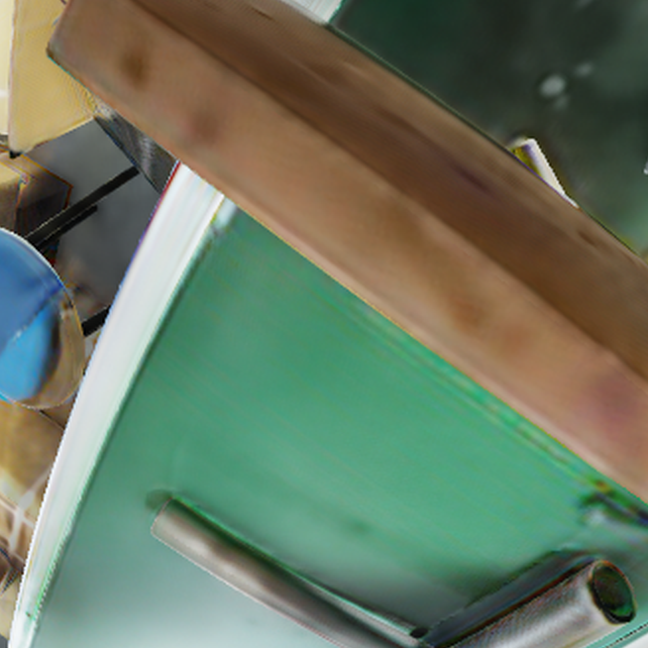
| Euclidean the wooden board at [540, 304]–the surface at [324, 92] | 4.8 cm |
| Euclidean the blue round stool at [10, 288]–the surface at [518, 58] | 68.2 cm |
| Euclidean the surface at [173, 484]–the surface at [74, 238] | 99.4 cm |
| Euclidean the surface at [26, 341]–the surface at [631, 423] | 74.8 cm |
